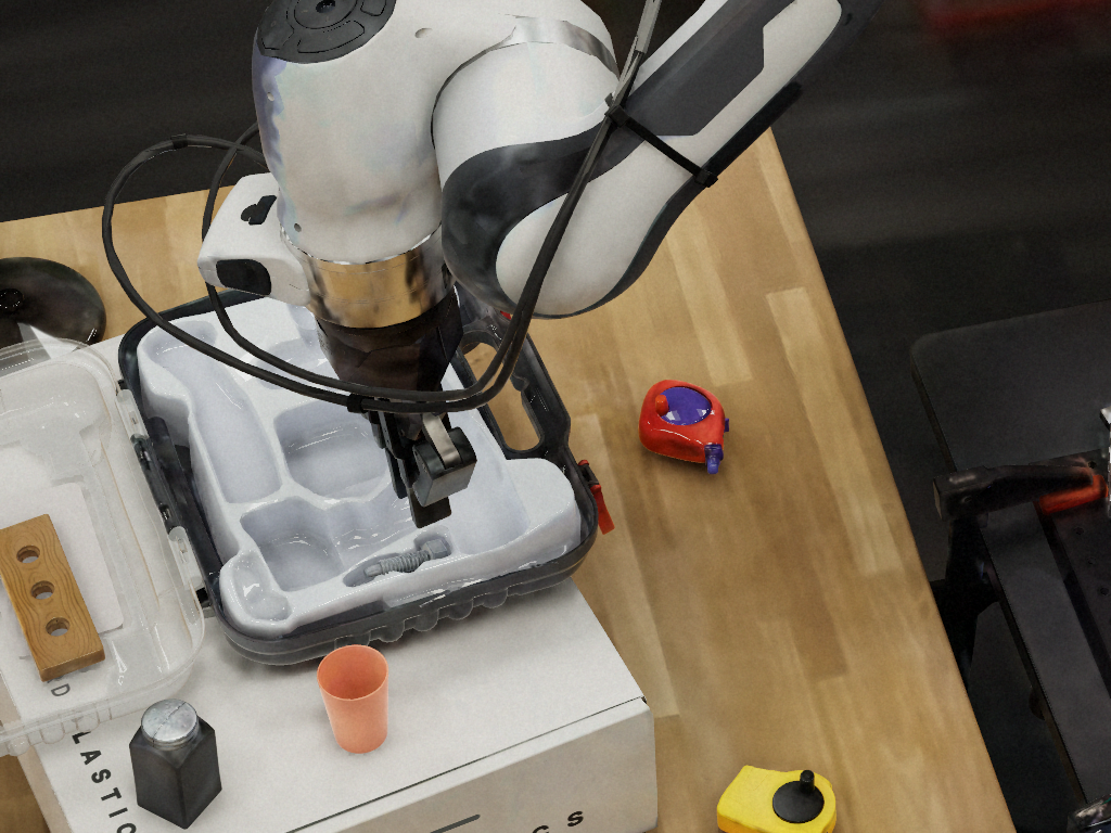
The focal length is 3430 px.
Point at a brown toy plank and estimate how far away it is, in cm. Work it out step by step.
Pixel: (87, 645)
Opposite edges: (13, 610), (77, 584)
Apparent size = √((77 - 13)² + (610 - 584)²) = 69 px
Physical size ≈ 4.0 cm
Depth = focal length × physical size / apparent size = 3430 × 4.0 / 69 = 198.8 cm
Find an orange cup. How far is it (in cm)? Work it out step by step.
Pixel: (352, 675)
Opposite edges: (352, 645), (352, 752)
Apparent size = 752 - 645 = 107 px
Physical size ≈ 6.1 cm
Depth = focal length × physical size / apparent size = 3430 × 6.1 / 107 = 195.5 cm
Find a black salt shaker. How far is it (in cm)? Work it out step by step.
Pixel: (175, 779)
Opposite edges: (132, 769), (217, 759)
Apparent size = √((217 - 132)² + (769 - 759)²) = 86 px
Physical size ≈ 4.7 cm
Depth = focal length × physical size / apparent size = 3430 × 4.7 / 86 = 187.5 cm
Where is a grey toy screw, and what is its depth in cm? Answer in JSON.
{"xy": [383, 567], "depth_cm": 193.9}
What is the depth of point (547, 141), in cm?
158.7
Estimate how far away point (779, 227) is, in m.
2.370
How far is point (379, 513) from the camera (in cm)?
199.8
